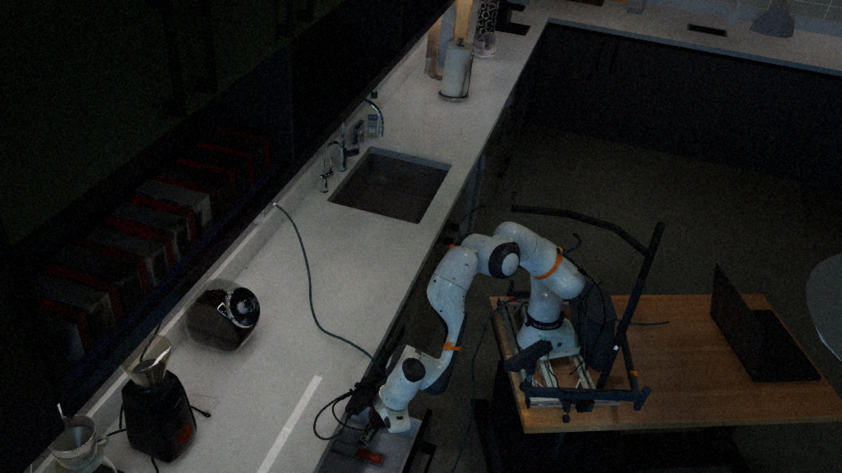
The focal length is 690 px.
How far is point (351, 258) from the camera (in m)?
2.643
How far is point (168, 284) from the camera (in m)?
1.487
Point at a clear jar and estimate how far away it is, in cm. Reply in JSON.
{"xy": [198, 318], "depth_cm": 213.2}
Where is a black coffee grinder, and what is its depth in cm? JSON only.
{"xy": [158, 415], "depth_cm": 177.8}
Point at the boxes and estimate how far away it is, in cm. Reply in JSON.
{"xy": [99, 281], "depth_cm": 133.4}
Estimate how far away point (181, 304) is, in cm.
219.7
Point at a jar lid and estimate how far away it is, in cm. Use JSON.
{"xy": [245, 304], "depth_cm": 213.1}
